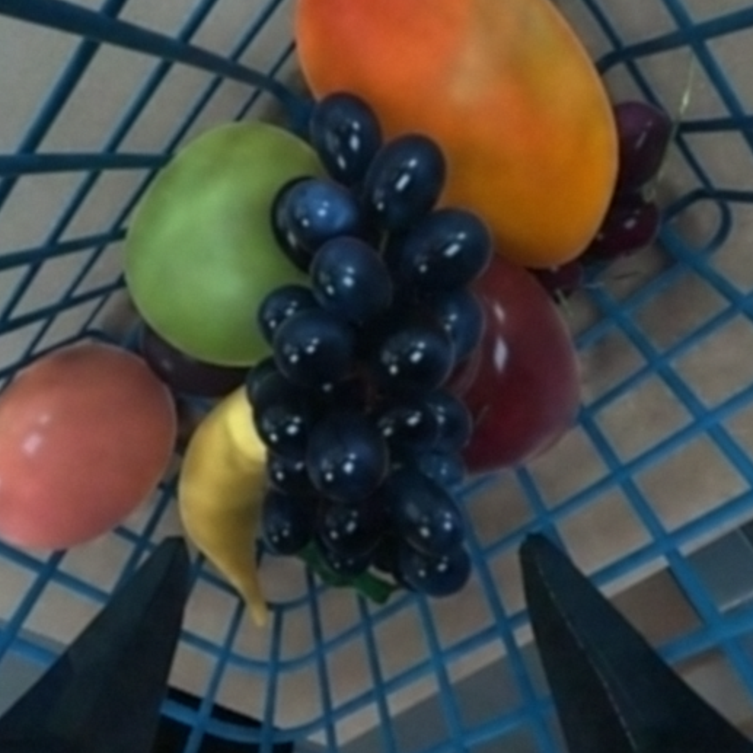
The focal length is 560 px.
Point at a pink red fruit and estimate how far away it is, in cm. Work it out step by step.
Position in the image: (50, 482)
Opposite edges: (8, 386), (133, 511)
Apparent size = sqrt((133 - 8)^2 + (511 - 386)^2) = 177 px
True size: about 6.0 cm
Distance = focal length * true size / apparent size = 560 * 6.0 / 177 = 19.0 cm
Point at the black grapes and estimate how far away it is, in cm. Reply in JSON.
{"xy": [357, 443], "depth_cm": 10.7}
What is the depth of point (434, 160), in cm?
11.8
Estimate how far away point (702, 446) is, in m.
0.27
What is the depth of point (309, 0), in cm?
12.8
